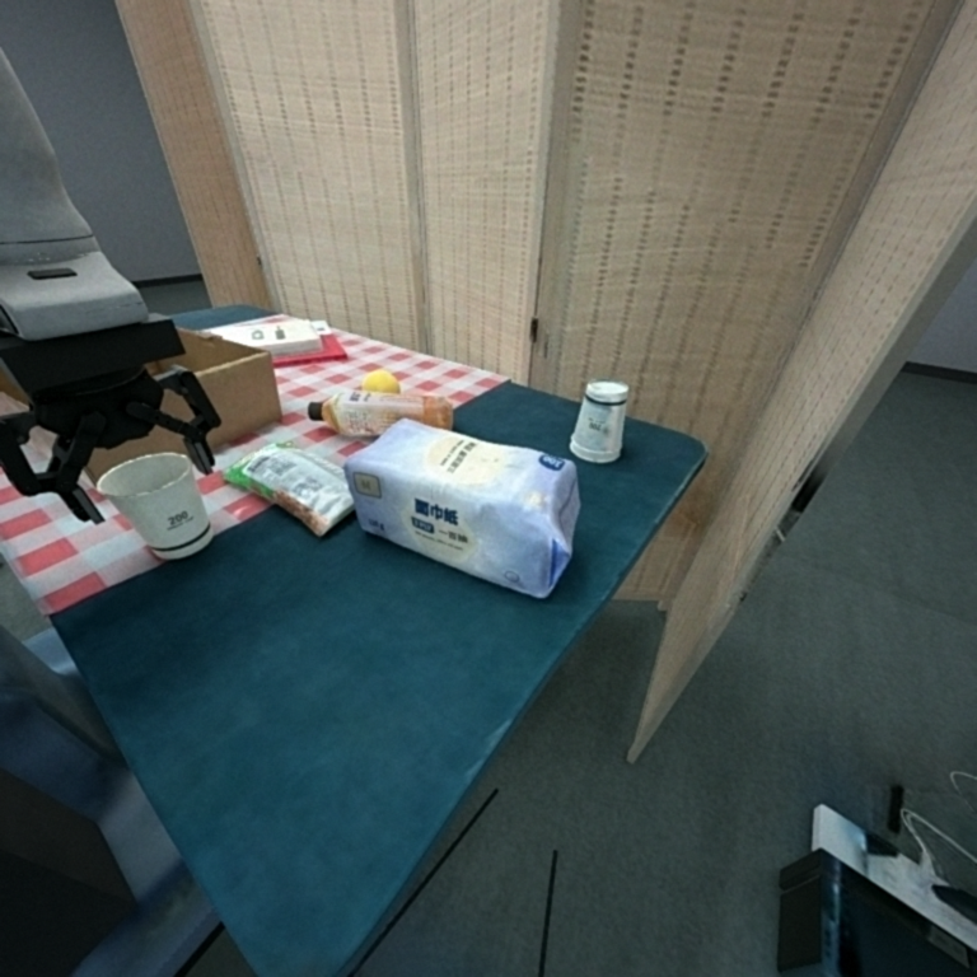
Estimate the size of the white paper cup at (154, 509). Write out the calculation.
True span: about 10.3 cm
Edge pixels: (139, 458), (169, 558)
Span in pixels = sqrt((169 - 139)^2 + (558 - 458)^2) = 104 px
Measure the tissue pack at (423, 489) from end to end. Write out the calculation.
True span: about 22.5 cm
Edge pixels: (343, 465), (573, 535)
Span in pixels = sqrt((573 - 343)^2 + (535 - 465)^2) = 240 px
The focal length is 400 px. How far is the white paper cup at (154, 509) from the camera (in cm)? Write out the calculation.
Depth = focal length * true span / span in pixels = 400 * 10.3 / 104 = 39.6 cm
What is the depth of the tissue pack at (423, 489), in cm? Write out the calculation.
Depth = focal length * true span / span in pixels = 400 * 22.5 / 240 = 37.5 cm
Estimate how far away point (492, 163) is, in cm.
73.9
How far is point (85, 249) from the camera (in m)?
0.270
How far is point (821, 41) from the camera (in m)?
0.541
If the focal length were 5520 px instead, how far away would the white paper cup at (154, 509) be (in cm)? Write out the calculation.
Depth = focal length * true span / span in pixels = 5520 * 10.3 / 104 = 546.7 cm
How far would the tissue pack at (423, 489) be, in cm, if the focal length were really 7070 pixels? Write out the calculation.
Depth = focal length * true span / span in pixels = 7070 * 22.5 / 240 = 662.8 cm
